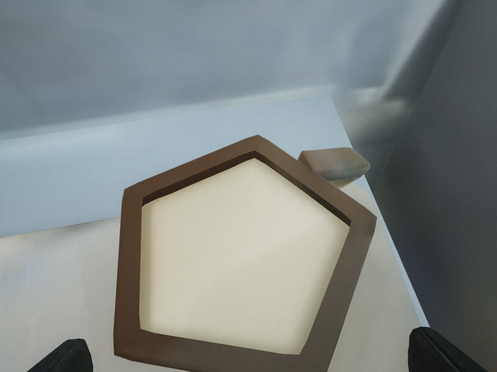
1. Please report the left/right offset of the brown mug from the gripper.
Roughly 0.5 centimeters to the left for the brown mug.
2. How far off are the gripper fingertips from the spot at pixel (227, 316)?
I estimate 1.3 centimeters.
3. To point directly at the brown mug, which way does the arm need to shift in the wrist camera view, upward or downward?
Move up in the image.
4. From fingertips to the spot at pixel (281, 212), what's the distance?
4.8 centimeters.
5. Is the target, the spot at pixel (397, 287), left or right of where the fingers are?
Looks like right.
6. Tell me how much farther the gripper must advance to line up with the brown mug.
Something like 3.0 centimeters.
